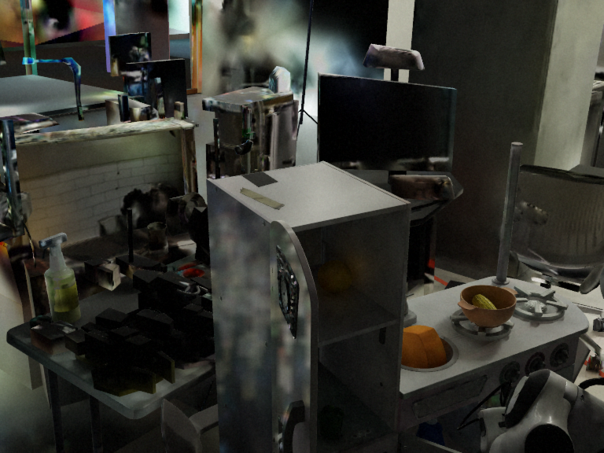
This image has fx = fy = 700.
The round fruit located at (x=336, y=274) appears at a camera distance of one hundred thirty-three centimetres.
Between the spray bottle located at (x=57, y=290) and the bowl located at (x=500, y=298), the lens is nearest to the bowl.
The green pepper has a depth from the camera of one hundred thirty centimetres.
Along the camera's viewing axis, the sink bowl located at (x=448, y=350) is one hundred forty-nine centimetres out.
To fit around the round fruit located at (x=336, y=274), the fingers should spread seven centimetres.
